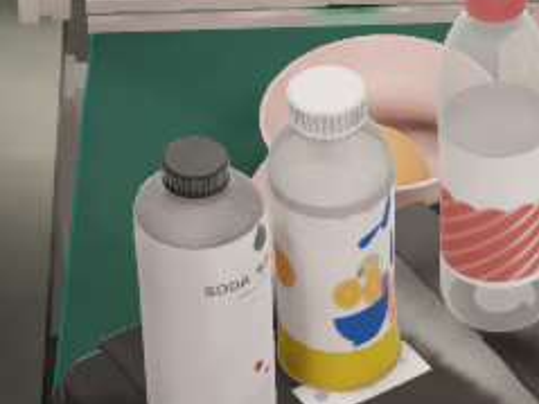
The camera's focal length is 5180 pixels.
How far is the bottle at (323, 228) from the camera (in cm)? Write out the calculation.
Real span ≈ 6.2 cm
Opposite edges: (273, 231), (394, 226)
Apparent span = √((394 - 273)² + (231 - 226)²) = 121 px
Distance = focal length · real span / apparent span = 5180 · 6.2 / 121 = 265.4 cm
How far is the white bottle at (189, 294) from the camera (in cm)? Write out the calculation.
Real span ≈ 6.5 cm
Opposite edges: (140, 296), (270, 291)
Apparent span = √((270 - 140)² + (296 - 291)²) = 130 px
Distance = focal length · real span / apparent span = 5180 · 6.5 / 130 = 259.0 cm
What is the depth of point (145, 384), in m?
2.683
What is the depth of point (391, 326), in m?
2.685
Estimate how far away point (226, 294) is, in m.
2.562
